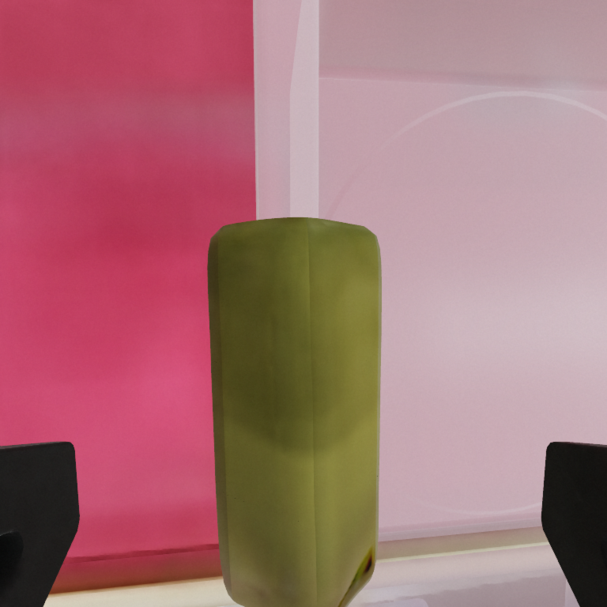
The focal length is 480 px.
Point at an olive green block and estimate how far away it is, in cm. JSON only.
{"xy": [310, 486], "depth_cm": 10.5}
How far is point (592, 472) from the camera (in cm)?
6.2
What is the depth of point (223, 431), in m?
0.116
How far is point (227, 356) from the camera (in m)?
0.112
